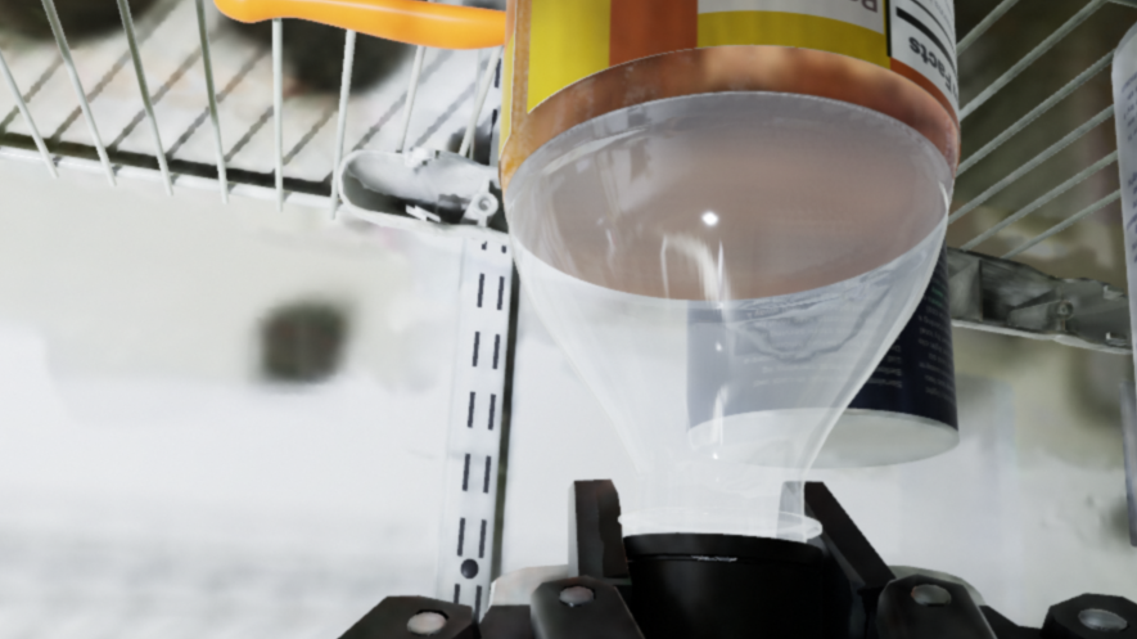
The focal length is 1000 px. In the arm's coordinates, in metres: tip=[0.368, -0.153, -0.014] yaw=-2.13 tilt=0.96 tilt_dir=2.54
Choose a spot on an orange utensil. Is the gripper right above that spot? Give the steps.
Orange utensil: at (449, 21)
Spot straight below the gripper: (693, 411)
Error right in the image ≈ -0.062 m
Error up in the image ≈ -0.106 m, after correcting for the viewing angle (in raw pixels, the point is above the landing spot)
Image right, in the arm's axes = (cos(yaw), sin(yaw)) = (cos(-2.13), sin(-2.13)) = (-0.531, -0.848)
Image up, in the arm's axes = (-sin(yaw), cos(yaw)) = (0.848, -0.531)
Move = error right × image right + error up × image up = -0.062 × (-0.531, -0.848) + (-0.106) × (0.848, -0.531) = (-0.057, 0.109) m
Target = tip + move = (0.368, -0.153) + (-0.057, 0.109) = (0.311, -0.044) m
Distance to move = √((-0.057)² + 0.109²) = 0.123 m
Lined up (within 0.02 m)? 0.123 ≥ 0.02, so no
